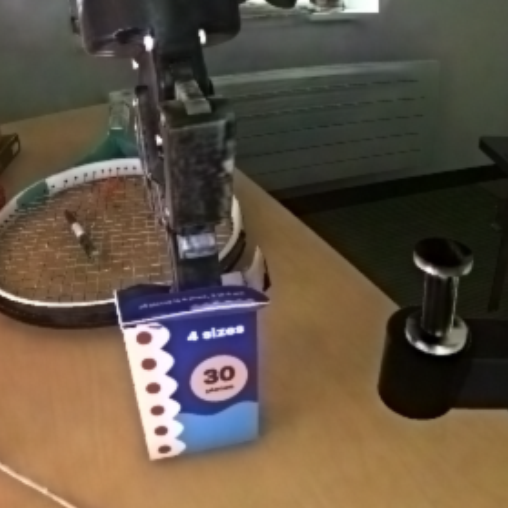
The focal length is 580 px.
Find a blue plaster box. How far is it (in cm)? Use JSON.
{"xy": [173, 365], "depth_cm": 30.7}
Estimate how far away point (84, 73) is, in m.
1.815
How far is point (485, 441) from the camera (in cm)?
32.6
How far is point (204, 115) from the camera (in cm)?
20.5
